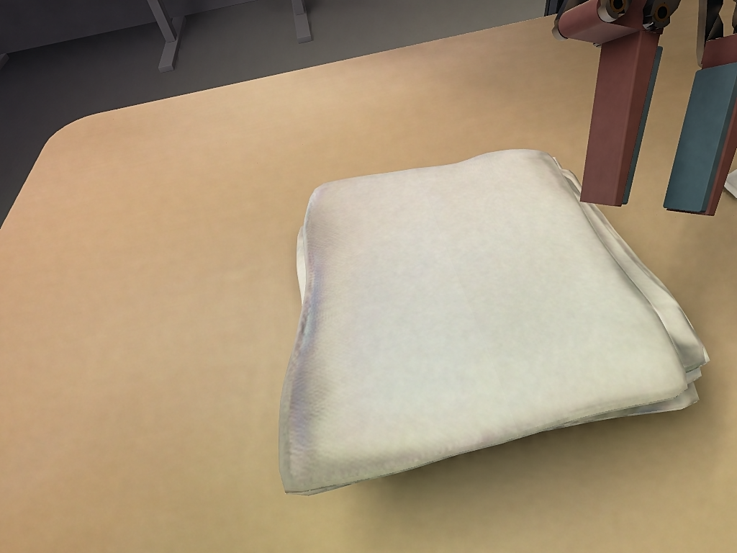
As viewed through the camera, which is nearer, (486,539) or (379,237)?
(486,539)

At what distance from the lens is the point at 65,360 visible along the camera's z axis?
28.9 cm

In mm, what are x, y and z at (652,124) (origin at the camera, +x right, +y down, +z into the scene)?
(222, -119, 358)

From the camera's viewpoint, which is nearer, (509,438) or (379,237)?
(509,438)

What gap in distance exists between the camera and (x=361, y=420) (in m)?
0.175

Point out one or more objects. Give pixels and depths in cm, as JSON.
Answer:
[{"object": "folded white towel", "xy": [523, 316], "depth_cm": 19.5}]

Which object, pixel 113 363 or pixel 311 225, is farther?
pixel 113 363

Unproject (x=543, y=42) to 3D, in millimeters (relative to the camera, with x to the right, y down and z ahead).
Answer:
(177, -237, 464)

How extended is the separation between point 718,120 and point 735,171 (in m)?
0.160

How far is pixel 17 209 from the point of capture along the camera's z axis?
1.316 ft

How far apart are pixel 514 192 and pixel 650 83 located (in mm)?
85

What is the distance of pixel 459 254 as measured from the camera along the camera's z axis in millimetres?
226

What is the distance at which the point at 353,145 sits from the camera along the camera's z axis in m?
0.395

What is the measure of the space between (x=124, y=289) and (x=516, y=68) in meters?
0.394

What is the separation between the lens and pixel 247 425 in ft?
0.804

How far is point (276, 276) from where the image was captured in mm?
310

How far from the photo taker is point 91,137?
0.464 m

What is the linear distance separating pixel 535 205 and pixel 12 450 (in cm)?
31.7
